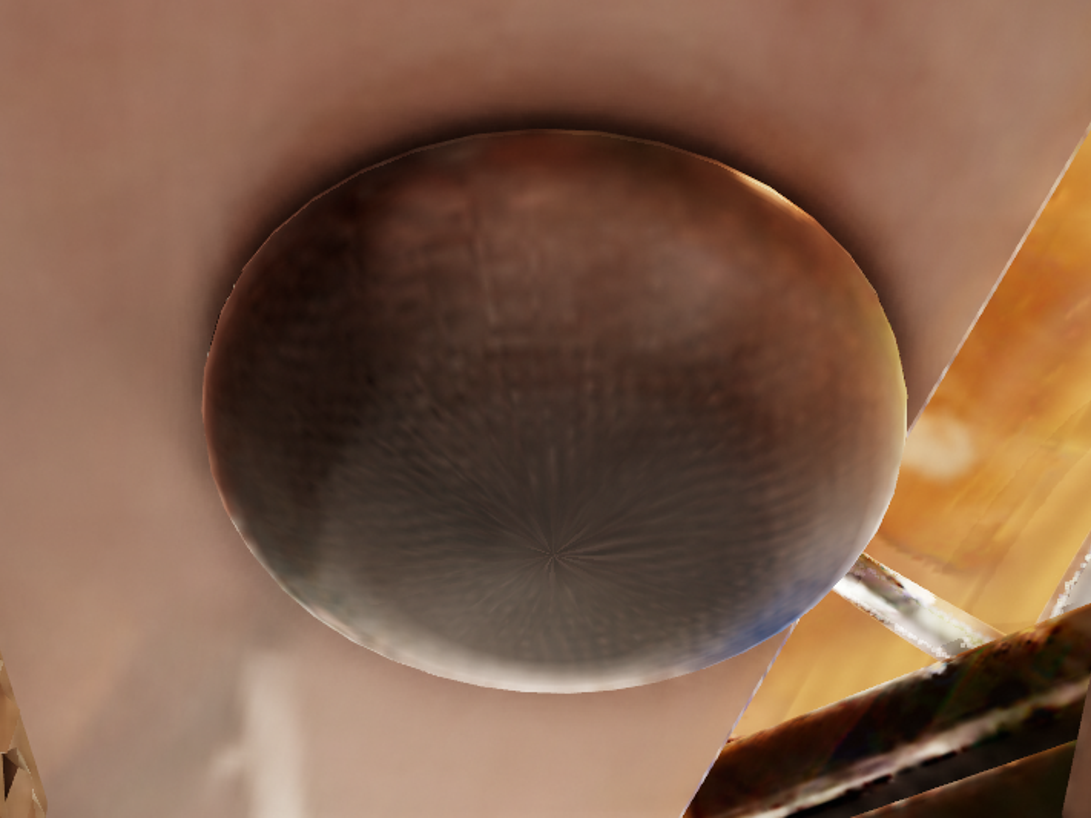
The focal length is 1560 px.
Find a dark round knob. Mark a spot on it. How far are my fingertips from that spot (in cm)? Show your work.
Where the fingertips would meet: pixel (555, 690), depth ≈ 10.3 cm
Dark round knob: pixel (606, 349), depth ≈ 10.5 cm
Ahead = object depth − fingertip depth = 10.5 − 10.3 = 0.2 cm
Right of the fingertips ≈ 0.3 cm
Down from the fingertips ≈ -2.2 cm
Straight-line distance = √(ahead² + right² + down²) = √(0.2² + 0.3² + (-2.2)²) = 2.2 cm
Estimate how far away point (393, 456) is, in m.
0.109
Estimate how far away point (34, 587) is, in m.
0.140
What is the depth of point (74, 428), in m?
0.128
